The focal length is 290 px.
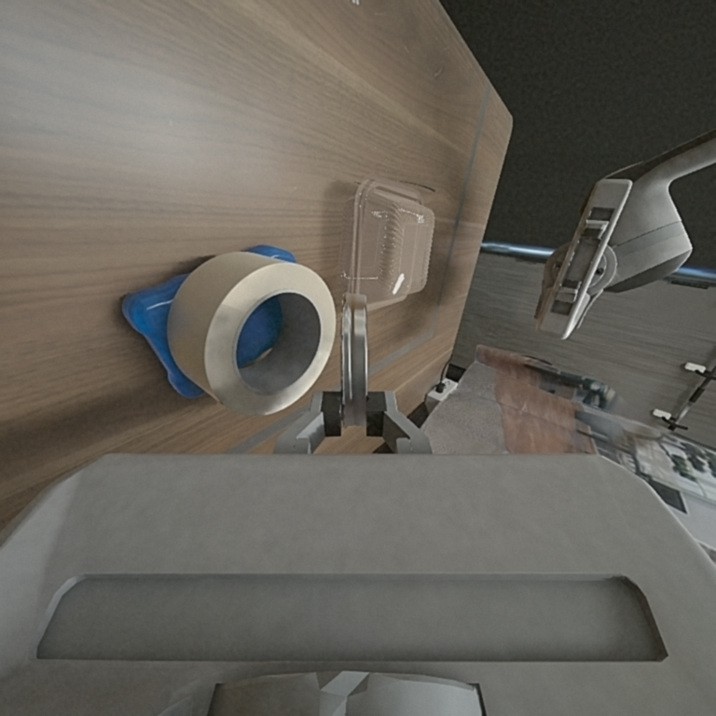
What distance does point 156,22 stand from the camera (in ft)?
0.51

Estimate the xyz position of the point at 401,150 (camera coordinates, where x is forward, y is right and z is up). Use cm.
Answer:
(36.1, 5.5, 26.3)

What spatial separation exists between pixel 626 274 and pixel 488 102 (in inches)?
15.02

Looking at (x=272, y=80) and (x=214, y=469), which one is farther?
(x=272, y=80)

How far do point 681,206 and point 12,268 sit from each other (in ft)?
6.60

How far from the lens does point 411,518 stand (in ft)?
0.28

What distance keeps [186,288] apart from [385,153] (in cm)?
29.1

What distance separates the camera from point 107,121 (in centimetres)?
15.4

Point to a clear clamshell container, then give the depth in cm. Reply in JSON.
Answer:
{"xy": [378, 209], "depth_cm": 27.9}

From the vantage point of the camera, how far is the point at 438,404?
2.560 feet

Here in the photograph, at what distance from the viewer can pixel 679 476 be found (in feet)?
2.10

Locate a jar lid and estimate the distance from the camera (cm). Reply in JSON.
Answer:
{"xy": [355, 331], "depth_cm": 14.3}

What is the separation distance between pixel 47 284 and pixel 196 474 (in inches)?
6.05

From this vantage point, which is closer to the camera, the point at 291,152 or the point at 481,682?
the point at 481,682

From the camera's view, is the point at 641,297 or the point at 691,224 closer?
the point at 691,224

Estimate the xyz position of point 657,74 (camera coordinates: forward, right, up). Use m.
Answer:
(1.172, 1.232, 1.167)

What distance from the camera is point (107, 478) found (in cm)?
9.4

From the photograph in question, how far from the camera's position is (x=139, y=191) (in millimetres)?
174

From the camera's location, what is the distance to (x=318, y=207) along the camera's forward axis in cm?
28.7
